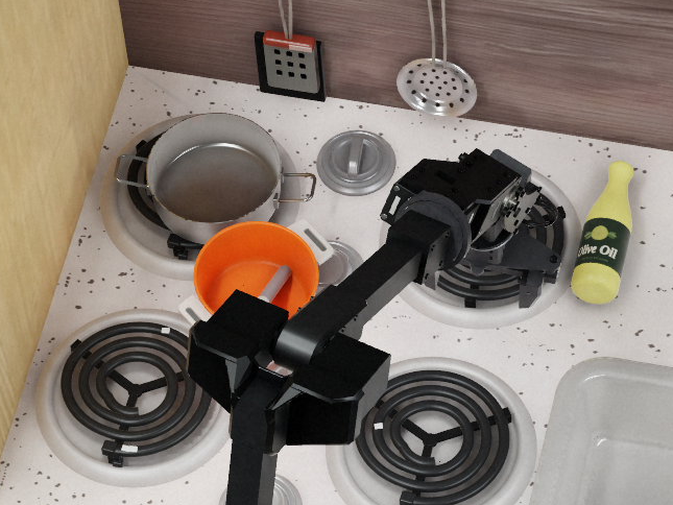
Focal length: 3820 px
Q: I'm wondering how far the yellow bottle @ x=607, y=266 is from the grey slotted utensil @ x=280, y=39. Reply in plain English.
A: Estimated: 0.28 metres.
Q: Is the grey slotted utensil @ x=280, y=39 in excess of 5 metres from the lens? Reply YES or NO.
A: NO.
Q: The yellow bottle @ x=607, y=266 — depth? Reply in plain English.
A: It's 2.58 metres away.
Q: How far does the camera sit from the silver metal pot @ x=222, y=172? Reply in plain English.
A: I'd estimate 2.66 metres.
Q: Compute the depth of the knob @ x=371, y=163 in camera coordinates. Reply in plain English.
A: 2.67 metres from the camera.
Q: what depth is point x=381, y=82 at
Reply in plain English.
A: That's 2.69 metres.
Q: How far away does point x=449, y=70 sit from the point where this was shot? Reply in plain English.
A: 2.65 metres, roughly.
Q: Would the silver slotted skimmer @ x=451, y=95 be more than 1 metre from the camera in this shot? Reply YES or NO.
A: YES.
